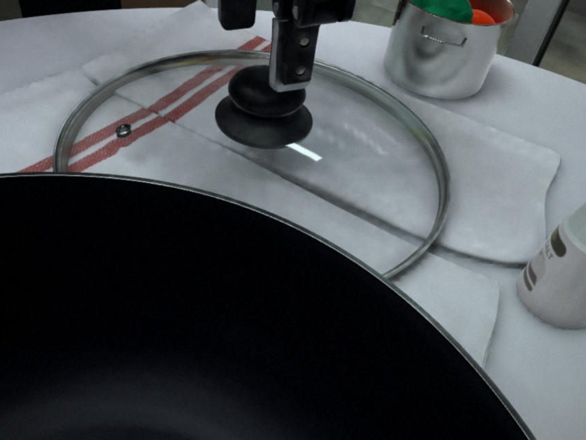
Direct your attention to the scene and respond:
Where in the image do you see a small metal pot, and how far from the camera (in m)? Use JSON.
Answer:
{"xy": [413, 45], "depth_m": 0.417}

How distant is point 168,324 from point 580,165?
1.083ft

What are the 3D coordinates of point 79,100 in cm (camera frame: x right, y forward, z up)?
(-14.4, 35.8, 8.0)

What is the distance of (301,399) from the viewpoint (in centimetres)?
20.6

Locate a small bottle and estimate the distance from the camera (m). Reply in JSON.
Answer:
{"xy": [561, 282], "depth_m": 0.263}

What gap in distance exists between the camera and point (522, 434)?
0.119m

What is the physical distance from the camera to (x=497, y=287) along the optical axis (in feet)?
0.934

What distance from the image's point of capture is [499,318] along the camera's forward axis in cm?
28.0

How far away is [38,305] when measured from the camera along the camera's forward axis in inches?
7.87

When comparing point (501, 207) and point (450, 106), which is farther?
point (450, 106)

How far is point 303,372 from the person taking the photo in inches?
7.82

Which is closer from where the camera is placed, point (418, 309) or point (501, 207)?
point (418, 309)

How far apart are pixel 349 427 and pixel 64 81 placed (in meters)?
0.303

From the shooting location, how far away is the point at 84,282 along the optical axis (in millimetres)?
197

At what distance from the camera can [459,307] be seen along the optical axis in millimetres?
271

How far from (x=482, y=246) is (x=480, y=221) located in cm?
2.1

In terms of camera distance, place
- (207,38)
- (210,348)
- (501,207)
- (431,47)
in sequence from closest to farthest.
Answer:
(210,348)
(501,207)
(431,47)
(207,38)

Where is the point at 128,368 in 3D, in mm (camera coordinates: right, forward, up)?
(-68, 220, -62)

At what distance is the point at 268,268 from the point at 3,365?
0.117 meters
